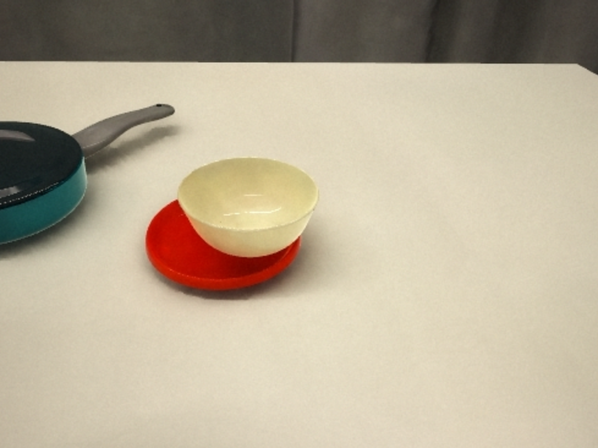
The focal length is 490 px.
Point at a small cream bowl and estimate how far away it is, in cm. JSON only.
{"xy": [275, 213], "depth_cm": 32.1}
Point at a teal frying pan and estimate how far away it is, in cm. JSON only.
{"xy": [67, 192], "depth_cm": 30.4}
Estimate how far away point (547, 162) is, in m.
0.451
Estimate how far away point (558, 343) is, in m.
0.275
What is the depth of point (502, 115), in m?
0.528
